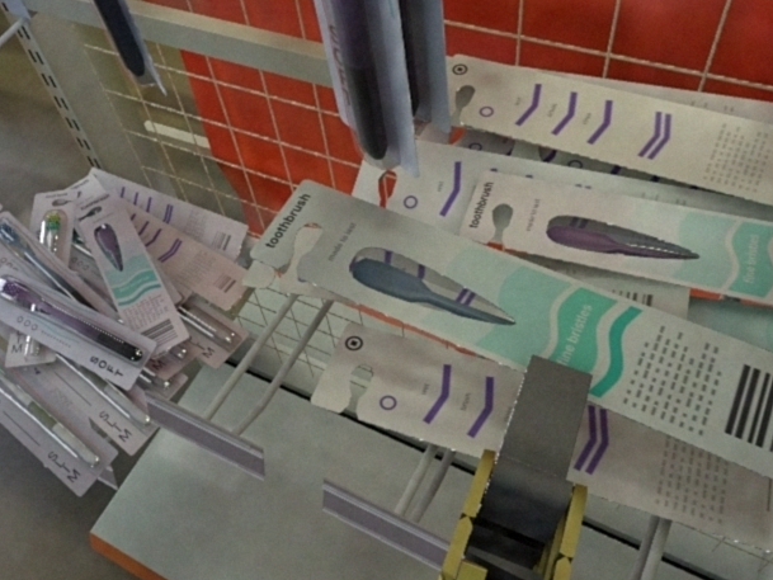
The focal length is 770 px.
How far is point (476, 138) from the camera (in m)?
0.481
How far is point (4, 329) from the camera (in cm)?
81.5
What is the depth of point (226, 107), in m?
0.857
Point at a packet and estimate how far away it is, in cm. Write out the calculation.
Location: (76, 466)
Opposite edges: (10, 432), (48, 391)
Span in pixels = sqrt((48 - 10)^2 + (432 - 391)^2) = 56 px
Actual span: about 5.2 cm
Depth = focal length * actual span / span in pixels = 770 * 5.2 / 56 = 71.5 cm
